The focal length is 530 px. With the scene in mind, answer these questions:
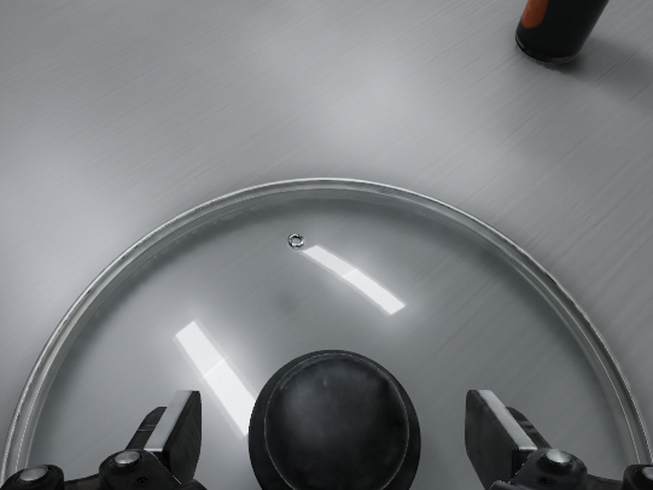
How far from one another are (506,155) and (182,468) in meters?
0.23

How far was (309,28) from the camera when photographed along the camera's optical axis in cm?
33.1

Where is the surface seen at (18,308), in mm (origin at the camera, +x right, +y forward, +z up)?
(-140, 239, -29)

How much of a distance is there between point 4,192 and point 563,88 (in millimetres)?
312

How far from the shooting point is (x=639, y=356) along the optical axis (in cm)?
23.9

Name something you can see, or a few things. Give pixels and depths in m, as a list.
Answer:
- small black spice jar (566, 6): 0.286 m

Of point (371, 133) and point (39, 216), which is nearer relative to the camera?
point (39, 216)

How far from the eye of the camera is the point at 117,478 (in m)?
0.11

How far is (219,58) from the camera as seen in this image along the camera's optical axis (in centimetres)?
31.6

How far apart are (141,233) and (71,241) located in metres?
0.03

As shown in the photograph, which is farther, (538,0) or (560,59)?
(560,59)

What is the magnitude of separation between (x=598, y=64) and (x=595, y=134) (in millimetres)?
56

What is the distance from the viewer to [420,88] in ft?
1.01

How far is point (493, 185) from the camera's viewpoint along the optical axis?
0.915ft

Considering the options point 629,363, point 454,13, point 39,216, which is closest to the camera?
point 629,363

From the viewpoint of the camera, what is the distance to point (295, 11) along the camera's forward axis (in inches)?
13.29

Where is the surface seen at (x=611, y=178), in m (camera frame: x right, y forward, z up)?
(0.149, 0.283, 0.035)

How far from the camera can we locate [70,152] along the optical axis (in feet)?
0.92
